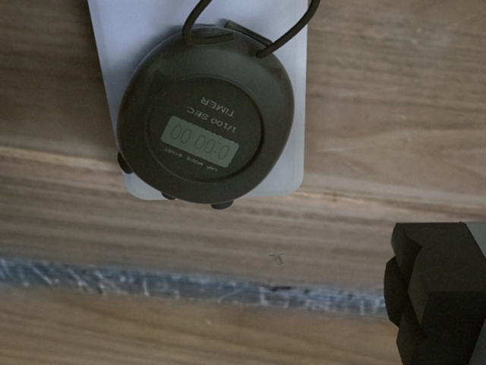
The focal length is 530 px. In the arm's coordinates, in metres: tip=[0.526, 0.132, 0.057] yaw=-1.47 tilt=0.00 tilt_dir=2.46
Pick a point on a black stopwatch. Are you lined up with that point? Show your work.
Black stopwatch: pixel (212, 149)
Spot straight below the gripper: (198, 40)
Gap right in the picture ≈ 0.004 m
Gap up in the picture ≈ -0.041 m
Picture right, in the arm's axes = (cos(yaw), sin(yaw)) = (cos(-1.47), sin(-1.47)) = (0.101, -0.995)
Picture up, in the arm's axes = (-sin(yaw), cos(yaw)) = (0.995, 0.101)
Move = gap right × picture right + gap up × picture up = 0.004 × (0.101, -0.995) + (-0.041) × (0.995, 0.101) = (-0.040, -0.008) m
Target = tip + move = (0.526, 0.132) + (-0.040, -0.008) = (0.486, 0.124) m
Distance to move = √((-0.040)² + (-0.008)²) = 0.041 m
Lined up (within 0.02 m)? 0.041 ≥ 0.02, so no
